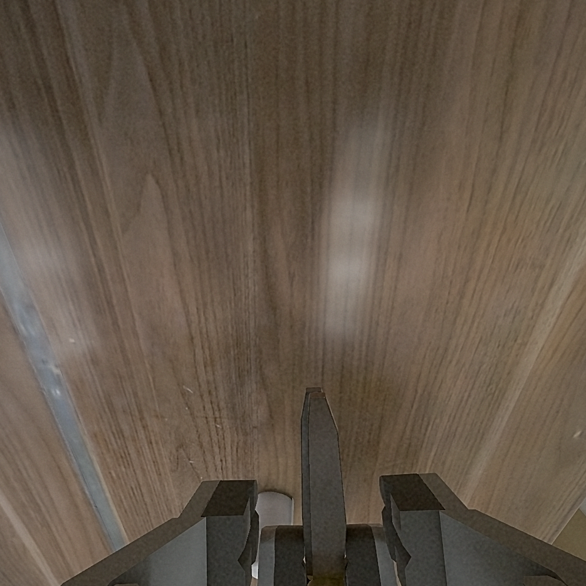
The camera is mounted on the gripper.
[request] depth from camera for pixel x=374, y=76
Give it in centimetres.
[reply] 13.2 cm
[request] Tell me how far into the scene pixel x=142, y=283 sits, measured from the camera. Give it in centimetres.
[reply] 17.7 cm
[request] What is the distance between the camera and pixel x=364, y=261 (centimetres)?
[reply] 16.9 cm
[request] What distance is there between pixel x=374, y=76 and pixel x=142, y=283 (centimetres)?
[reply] 17.4 cm
